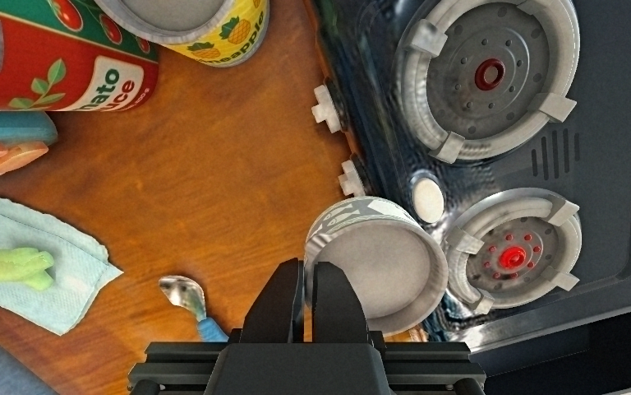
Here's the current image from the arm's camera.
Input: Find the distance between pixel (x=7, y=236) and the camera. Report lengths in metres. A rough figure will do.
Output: About 0.18 m
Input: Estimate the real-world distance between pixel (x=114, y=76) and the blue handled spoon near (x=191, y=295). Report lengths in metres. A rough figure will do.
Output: About 0.17 m
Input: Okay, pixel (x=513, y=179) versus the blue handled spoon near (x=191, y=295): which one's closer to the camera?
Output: Pixel (x=513, y=179)
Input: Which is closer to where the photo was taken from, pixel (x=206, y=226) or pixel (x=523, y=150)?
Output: Pixel (x=523, y=150)
